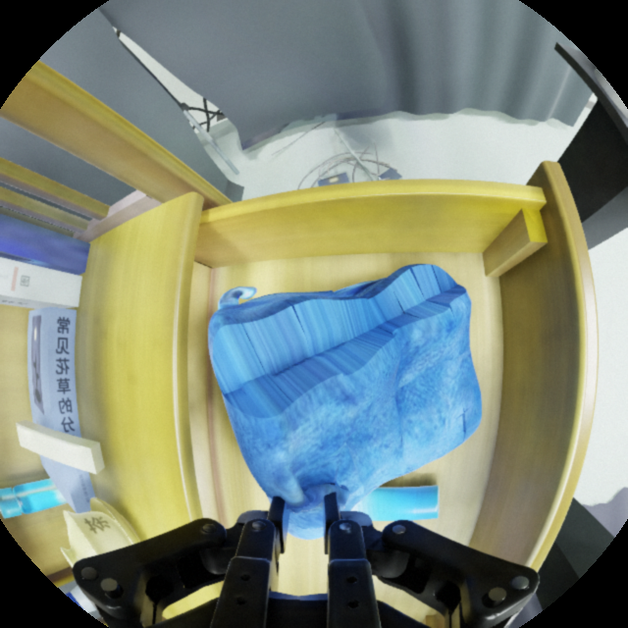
How far should I advance the hand so its fingertips are level with the light blue book @ (x=60, y=398)? (Unit: m) Leave out the unit. 0.06
How far should I advance the hand so its fingertips are level with the slim white carton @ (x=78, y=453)? (Unit: m) Leave out the unit. 0.04
My hand camera: how far up or down to the slim white carton from my aim? (Unit: m) Leave out the unit. Use signs: + is down. 0.04
For alignment with the light blue book @ (x=60, y=398), is a rightward move of the end effector required? (Y/N) N
How far sideways must you move the gripper to be aligned with the slim white carton? (Unit: m) Leave out the unit. Count left as positive. 0.23
